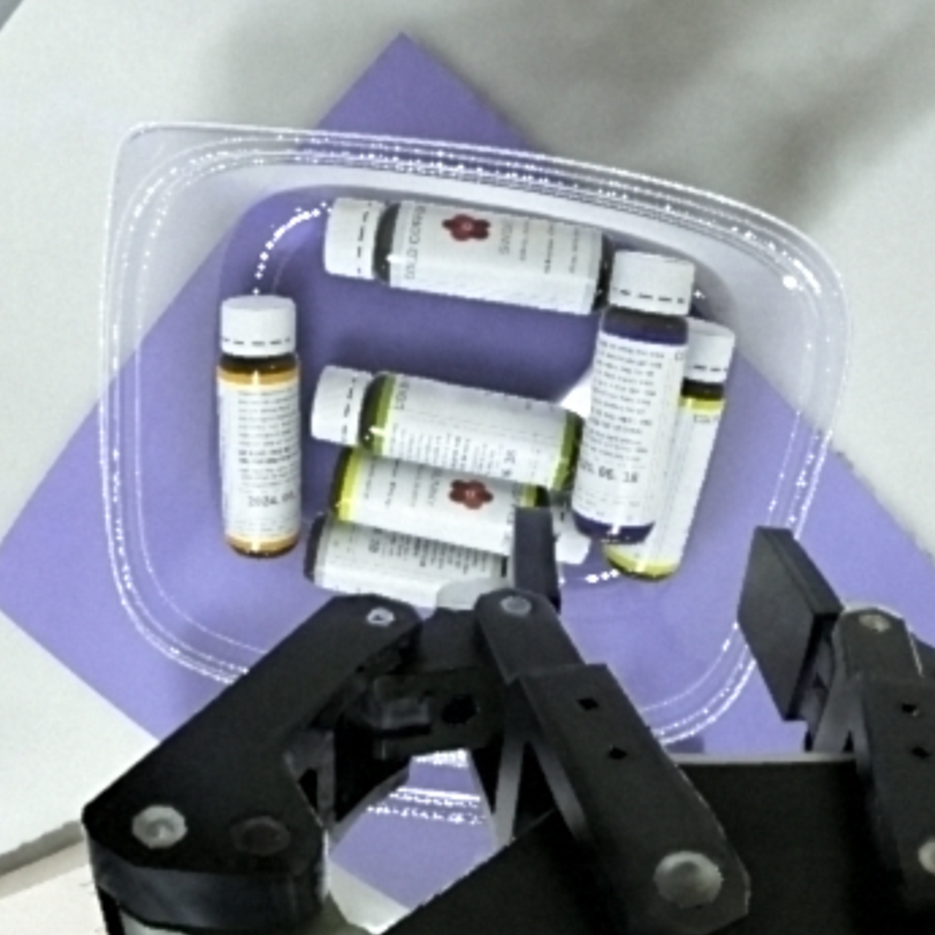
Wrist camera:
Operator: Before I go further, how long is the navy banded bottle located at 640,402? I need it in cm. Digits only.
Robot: 6.3
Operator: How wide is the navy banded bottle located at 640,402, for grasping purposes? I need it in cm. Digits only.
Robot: 2.3
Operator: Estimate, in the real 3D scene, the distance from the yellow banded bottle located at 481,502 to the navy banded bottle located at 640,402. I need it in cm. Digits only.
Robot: 5.8
